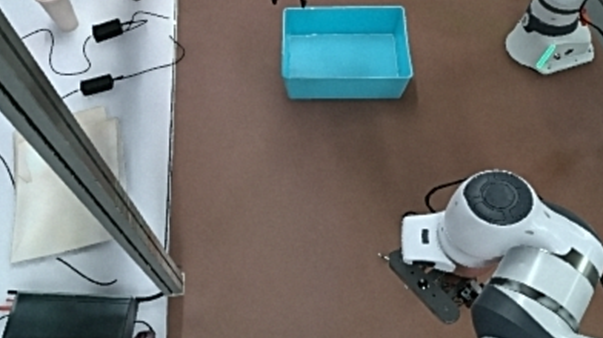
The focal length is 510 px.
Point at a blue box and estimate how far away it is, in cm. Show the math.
Location: (325, 48)
Edges: (283, 52), (408, 52)
Apparent span = 408 - 283 = 125 px
Actual span ≈ 32.8 cm
Depth = focal length · actual span / apparent span = 510 · 32.8 / 125 = 133.8 cm
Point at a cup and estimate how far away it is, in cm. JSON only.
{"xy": [65, 22], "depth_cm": 146.5}
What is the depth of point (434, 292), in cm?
68.7
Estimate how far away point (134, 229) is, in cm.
76.7
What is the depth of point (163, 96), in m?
1.37
